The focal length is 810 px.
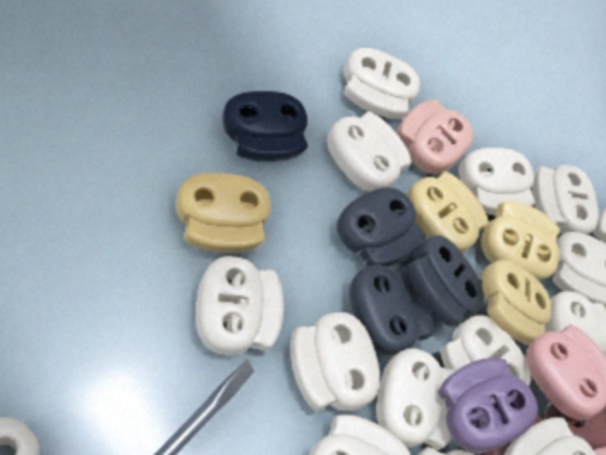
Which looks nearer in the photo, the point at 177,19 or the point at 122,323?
the point at 122,323

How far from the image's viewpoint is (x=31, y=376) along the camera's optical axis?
0.490ft

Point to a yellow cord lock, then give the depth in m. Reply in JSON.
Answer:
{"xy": [215, 222], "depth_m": 0.167}

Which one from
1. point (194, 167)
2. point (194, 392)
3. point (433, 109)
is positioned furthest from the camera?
point (433, 109)

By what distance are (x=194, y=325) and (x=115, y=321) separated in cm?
1.5

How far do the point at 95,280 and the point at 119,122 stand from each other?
0.037 metres

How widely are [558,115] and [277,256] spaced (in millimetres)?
97

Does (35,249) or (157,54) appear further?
(157,54)

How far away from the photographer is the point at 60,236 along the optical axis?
162mm

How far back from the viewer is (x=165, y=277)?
16.5 centimetres

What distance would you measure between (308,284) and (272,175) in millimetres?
27

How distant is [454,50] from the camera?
0.220 metres

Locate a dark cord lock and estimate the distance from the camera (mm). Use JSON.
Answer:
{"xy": [400, 229], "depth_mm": 180}

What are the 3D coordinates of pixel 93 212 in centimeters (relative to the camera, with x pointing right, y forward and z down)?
(-4.2, 16.7, -0.3)

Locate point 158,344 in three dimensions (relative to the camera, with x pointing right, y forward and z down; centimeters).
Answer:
(-2.8, 15.9, 2.2)

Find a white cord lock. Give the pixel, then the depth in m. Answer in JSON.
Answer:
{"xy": [335, 345], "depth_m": 0.163}

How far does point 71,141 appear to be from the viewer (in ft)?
0.564

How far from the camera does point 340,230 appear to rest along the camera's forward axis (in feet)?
0.583

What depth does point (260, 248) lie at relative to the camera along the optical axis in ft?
0.573

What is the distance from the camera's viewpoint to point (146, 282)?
0.163 metres
